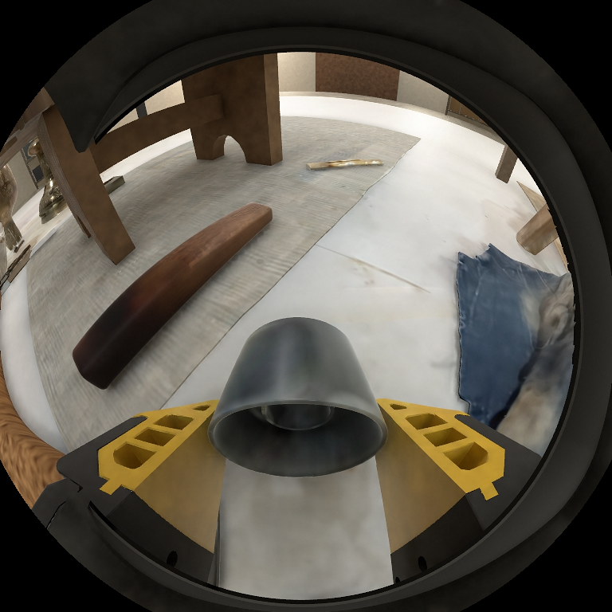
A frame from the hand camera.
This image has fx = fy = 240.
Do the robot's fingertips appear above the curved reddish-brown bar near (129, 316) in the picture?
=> No.
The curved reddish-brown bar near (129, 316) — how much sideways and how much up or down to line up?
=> Move 0.122 metres left and 0.017 metres up to align with the curved reddish-brown bar.
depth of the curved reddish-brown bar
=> About 0.136 metres.
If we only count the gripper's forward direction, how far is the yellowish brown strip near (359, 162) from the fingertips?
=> The yellowish brown strip: 0.360 metres.
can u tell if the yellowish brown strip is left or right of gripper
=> That's right.
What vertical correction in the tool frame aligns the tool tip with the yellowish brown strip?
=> You need 0.188 metres up.
